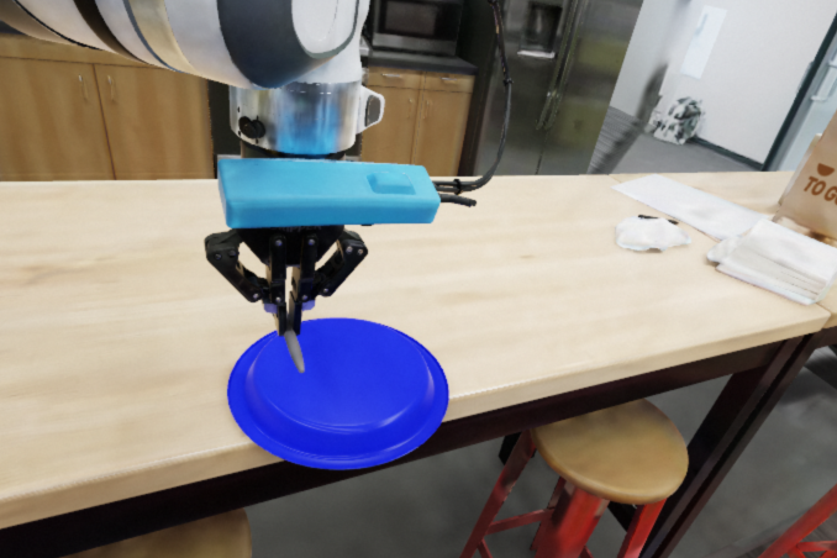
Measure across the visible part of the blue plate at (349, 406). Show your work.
Real span ≈ 22.1 cm
Edges: (227, 393), (449, 393)
Span in the image = 449 − 227 = 222 px
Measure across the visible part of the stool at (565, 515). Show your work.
Real span ≈ 33.3 cm
Edges: (497, 479), (639, 555)
Span in the image = √((639 − 497)² + (555 − 479)²) = 161 px
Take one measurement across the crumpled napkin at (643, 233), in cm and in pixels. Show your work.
Real span ≈ 14.1 cm
Edges: (614, 232), (688, 235)
Span in the image = √((688 − 614)² + (235 − 232)²) = 74 px
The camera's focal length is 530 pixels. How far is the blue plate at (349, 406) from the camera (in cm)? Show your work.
Distance = focal length × real span ÷ span in the image = 530 × 22.1 ÷ 222 = 52.8 cm
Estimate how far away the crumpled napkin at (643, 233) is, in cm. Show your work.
Distance = focal length × real span ÷ span in the image = 530 × 14.1 ÷ 74 = 101.0 cm
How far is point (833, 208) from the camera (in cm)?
110.8
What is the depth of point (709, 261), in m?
0.976
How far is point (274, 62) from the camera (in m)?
0.253
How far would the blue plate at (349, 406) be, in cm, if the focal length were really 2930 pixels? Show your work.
Distance = focal length × real span ÷ span in the image = 2930 × 22.1 ÷ 222 = 291.7 cm
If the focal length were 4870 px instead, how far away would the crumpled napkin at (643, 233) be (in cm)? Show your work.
Distance = focal length × real span ÷ span in the image = 4870 × 14.1 ÷ 74 = 927.9 cm
